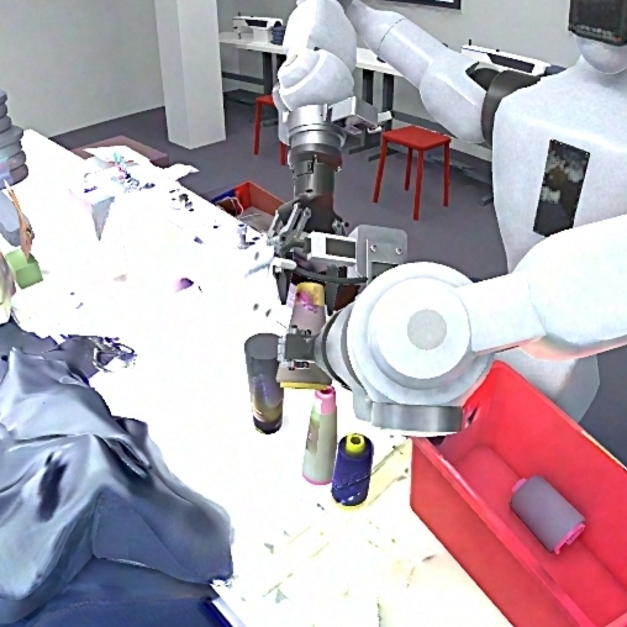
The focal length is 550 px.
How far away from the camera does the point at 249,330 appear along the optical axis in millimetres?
929

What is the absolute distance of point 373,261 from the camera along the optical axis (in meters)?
0.40

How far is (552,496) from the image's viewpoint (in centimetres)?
67.5

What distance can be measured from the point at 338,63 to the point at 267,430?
54.0 cm

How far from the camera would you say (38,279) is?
3.874 feet

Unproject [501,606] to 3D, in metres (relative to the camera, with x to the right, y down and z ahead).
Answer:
(0.244, 0.360, 0.591)

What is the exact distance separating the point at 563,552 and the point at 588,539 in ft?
0.13

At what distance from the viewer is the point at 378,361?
306 millimetres

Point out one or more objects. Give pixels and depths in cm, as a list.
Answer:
- dark blue thread cone (356,473): 68.3 cm

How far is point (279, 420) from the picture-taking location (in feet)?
2.73

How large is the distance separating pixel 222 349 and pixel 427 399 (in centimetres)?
73.4

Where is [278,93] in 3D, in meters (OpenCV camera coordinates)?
(-0.042, -0.293, 0.688)

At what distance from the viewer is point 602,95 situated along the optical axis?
2.159 feet

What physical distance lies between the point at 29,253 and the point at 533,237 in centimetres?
104.7

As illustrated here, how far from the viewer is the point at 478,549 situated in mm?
603

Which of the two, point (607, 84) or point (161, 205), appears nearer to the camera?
point (607, 84)

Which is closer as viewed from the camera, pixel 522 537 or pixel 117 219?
pixel 522 537

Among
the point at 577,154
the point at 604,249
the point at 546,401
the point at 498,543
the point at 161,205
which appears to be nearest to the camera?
the point at 604,249
